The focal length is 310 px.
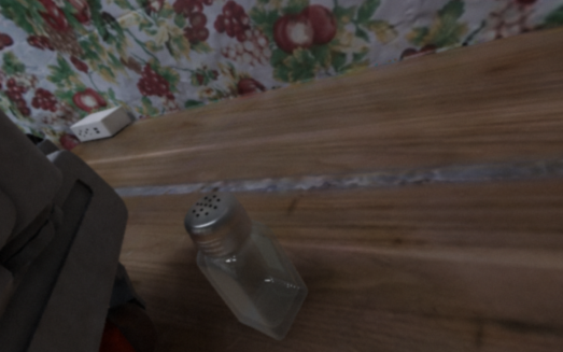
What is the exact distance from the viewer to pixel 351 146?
13.18 inches

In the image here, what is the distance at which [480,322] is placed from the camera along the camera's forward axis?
163 millimetres

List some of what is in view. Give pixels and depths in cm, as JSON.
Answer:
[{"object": "white power socket box", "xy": [96, 127], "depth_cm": 71.6}, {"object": "clear glass shaker", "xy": [267, 304], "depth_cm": 17.5}]

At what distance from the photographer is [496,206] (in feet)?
0.707

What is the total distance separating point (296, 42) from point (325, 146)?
9.15 inches

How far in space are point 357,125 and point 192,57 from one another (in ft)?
1.211

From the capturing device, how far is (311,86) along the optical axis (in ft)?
1.683

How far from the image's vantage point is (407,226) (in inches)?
8.96

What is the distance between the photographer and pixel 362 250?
0.225 metres

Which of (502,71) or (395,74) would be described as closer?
(502,71)

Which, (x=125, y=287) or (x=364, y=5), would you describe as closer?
(x=125, y=287)

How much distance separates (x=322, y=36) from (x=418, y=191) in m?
0.324

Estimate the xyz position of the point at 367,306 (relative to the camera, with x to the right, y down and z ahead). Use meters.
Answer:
(0.053, 0.081, 0.190)

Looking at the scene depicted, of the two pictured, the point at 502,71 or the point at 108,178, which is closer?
the point at 502,71

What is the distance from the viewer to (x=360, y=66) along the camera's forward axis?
1.619 feet

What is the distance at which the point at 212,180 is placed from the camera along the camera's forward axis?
386 millimetres

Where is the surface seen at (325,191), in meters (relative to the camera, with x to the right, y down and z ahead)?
(0.041, 0.015, 0.292)

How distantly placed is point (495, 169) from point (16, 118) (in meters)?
1.058
